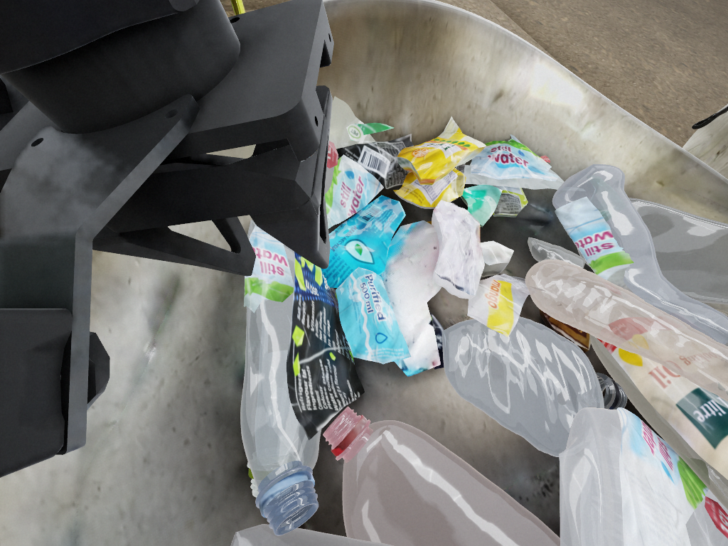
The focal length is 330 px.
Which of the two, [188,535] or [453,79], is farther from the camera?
[453,79]

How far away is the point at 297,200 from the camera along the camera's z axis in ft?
0.310

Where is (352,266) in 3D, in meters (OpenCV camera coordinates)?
(-0.009, -0.005, 0.273)

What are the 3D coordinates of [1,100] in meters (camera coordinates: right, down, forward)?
(-0.649, -0.309, 0.589)

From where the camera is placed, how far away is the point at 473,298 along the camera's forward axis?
286 millimetres

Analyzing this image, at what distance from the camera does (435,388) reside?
0.273 m

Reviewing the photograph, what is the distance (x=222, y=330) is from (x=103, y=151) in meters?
0.197

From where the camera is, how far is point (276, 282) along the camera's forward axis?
0.805ft

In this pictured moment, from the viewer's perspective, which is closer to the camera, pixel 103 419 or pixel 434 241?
pixel 103 419

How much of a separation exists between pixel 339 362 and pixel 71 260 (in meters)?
0.200

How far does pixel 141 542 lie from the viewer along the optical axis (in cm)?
16.5

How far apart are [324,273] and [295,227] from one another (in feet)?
0.527

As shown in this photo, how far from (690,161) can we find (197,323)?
469 mm

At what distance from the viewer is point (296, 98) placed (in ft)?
0.247

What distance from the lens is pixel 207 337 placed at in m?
0.241

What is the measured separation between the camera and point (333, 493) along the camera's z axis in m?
0.229
